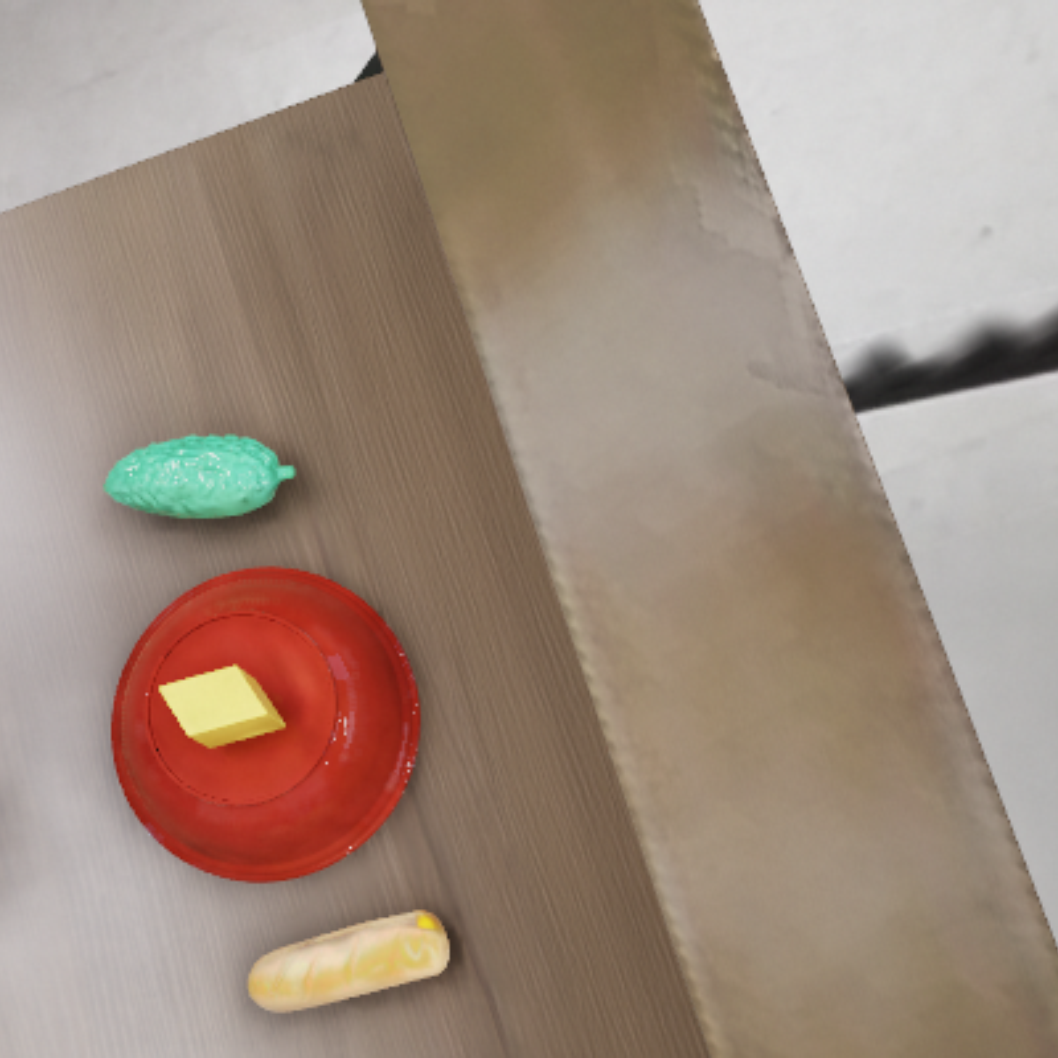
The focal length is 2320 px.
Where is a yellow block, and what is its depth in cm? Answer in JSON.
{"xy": [202, 707], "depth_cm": 108.2}
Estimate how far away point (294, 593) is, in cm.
114.7
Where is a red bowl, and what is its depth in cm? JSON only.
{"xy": [212, 808], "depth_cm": 111.3}
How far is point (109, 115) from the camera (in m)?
2.015
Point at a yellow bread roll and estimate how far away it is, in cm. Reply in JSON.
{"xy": [326, 966], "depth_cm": 111.0}
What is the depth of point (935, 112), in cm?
186.1
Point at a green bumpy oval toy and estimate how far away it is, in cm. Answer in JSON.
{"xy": [167, 469], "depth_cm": 116.7}
